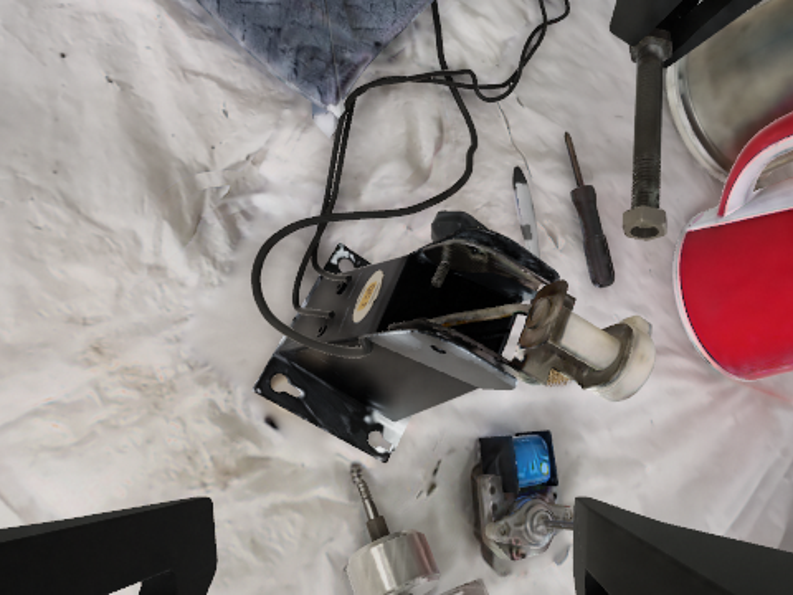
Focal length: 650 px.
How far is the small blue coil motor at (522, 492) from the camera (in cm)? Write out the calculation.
Actual span ≈ 8.0 cm
Endpoints: (515, 433), (531, 556)
Span in the image = √((531 - 515)² + (556 - 433)²) = 124 px
Depth = focal length × actual span / span in the image = 650 × 8.0 / 124 = 41.9 cm
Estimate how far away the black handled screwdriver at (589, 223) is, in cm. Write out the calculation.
Actual span ≈ 13.3 cm
Endpoints: (568, 132), (605, 287)
Span in the image = √((605 - 568)² + (287 - 132)²) = 159 px
Depth = focal length × actual span / span in the image = 650 × 13.3 / 159 = 54.4 cm
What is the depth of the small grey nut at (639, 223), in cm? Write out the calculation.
Actual span ≈ 1.2 cm
Endpoints: (622, 223), (667, 223)
Span in the image = 667 - 622 = 45 px
Depth = focal length × actual span / span in the image = 650 × 1.2 / 45 = 17.3 cm
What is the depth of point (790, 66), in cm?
56.0
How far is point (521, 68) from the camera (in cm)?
52.9
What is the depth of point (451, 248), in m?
0.298
